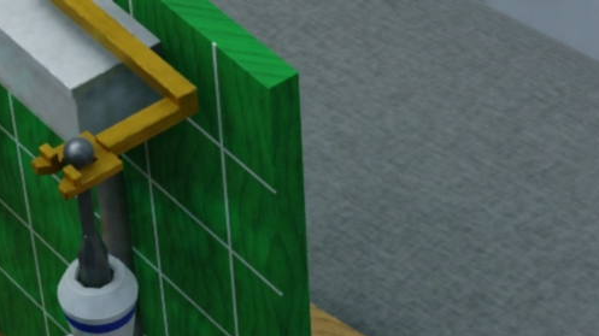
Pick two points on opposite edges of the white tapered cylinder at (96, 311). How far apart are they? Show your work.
Physical size: about 2.0 cm
Edges: (62, 311), (134, 311)
Apparent size = 134 - 62 = 72 px
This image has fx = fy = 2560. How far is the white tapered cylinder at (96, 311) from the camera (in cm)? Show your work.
Depth = focal length * physical size / apparent size = 2560 * 2.0 / 72 = 71.1 cm
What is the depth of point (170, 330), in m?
0.80
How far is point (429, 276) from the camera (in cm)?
96.1
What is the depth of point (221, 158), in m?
0.70
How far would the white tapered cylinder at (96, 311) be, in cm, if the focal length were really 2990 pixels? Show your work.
Depth = focal length * physical size / apparent size = 2990 * 2.0 / 72 = 83.1 cm
